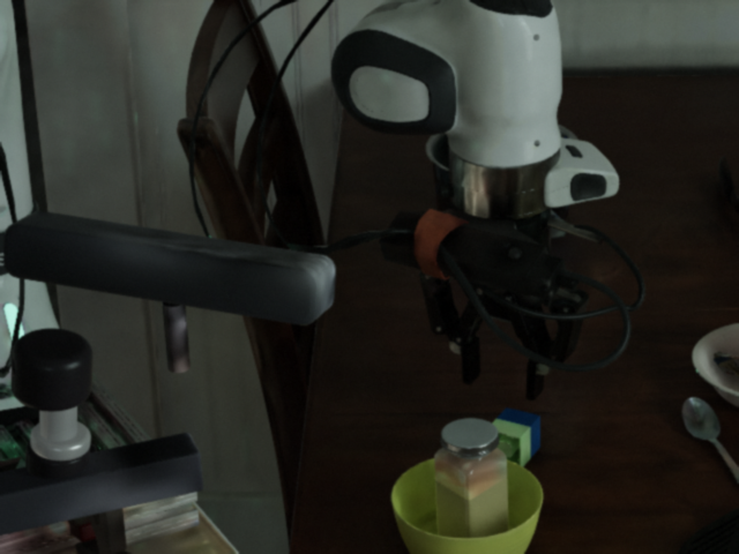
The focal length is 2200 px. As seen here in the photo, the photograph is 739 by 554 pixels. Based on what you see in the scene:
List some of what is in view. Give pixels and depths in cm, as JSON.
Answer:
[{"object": "silver spoon", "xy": [701, 420], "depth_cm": 188.3}]

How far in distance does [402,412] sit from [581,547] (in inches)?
9.90

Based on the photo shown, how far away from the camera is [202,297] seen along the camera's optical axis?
1124 mm

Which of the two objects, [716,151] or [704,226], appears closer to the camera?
[704,226]

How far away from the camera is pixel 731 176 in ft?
7.600

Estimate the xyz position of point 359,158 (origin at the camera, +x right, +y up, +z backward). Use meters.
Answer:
(-0.011, 0.128, -2.386)

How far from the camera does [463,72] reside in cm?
166.5

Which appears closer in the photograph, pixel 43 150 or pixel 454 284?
pixel 454 284

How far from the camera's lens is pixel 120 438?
6.009ft

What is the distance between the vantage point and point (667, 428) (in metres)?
1.886

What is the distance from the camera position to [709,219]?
2229mm

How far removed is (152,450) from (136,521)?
1.854ft

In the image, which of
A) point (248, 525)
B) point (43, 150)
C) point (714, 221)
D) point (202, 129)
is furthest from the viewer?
point (248, 525)

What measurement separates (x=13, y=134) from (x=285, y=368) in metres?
0.408

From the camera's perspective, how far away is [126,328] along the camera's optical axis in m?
2.776

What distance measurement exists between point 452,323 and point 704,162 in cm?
62.1

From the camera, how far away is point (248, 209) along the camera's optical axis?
200.3cm

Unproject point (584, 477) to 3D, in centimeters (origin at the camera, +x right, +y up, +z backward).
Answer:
(17.9, -16.6, -182.5)
